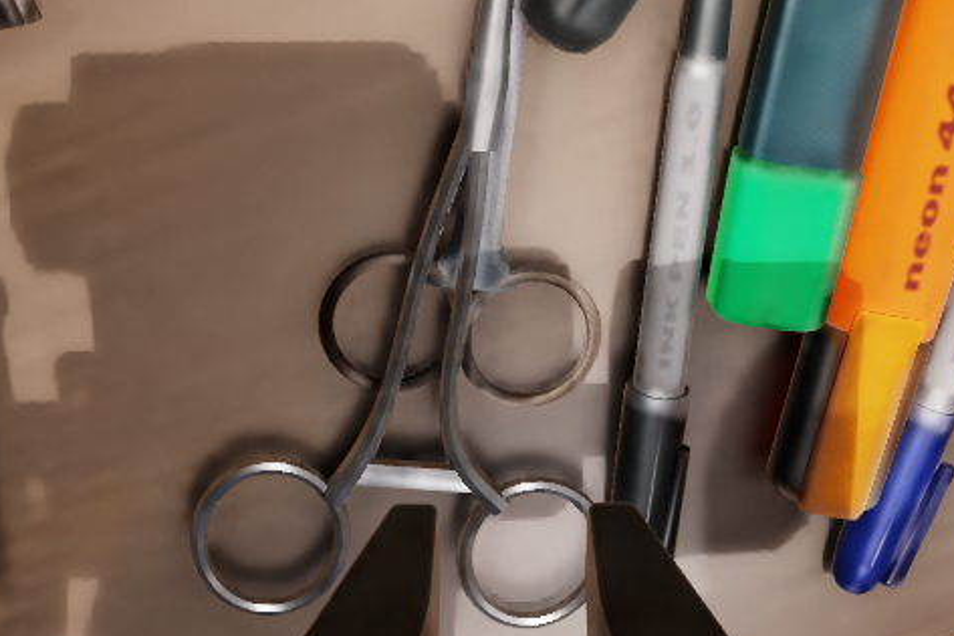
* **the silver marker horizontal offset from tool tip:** 1.2 in to the right
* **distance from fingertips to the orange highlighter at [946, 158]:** 6.1 in
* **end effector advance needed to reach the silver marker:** 4.9 in
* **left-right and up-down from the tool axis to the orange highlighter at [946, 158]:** 3.2 in to the right, then 1.1 in down
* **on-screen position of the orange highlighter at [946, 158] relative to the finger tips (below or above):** above
